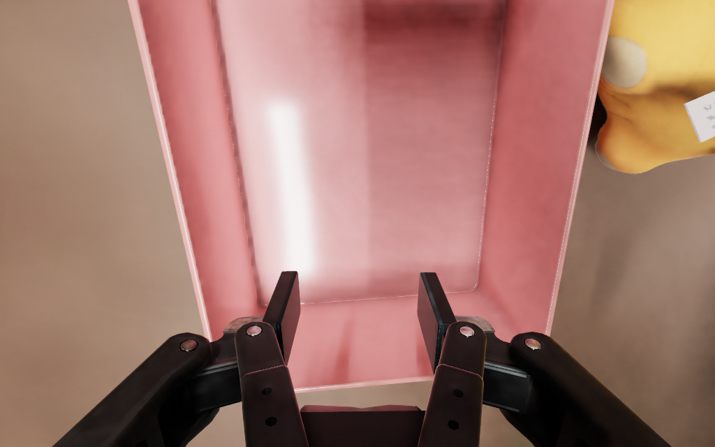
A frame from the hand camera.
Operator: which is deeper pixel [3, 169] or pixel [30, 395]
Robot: Pixel [30, 395].
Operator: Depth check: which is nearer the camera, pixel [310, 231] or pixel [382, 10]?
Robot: Pixel [382, 10].
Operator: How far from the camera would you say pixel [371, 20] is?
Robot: Around 10.5 inches.
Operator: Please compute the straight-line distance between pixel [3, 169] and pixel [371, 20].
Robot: Around 12.2 inches.
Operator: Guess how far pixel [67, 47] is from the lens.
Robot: Around 10.2 inches.
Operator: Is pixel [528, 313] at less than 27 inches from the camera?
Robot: Yes.
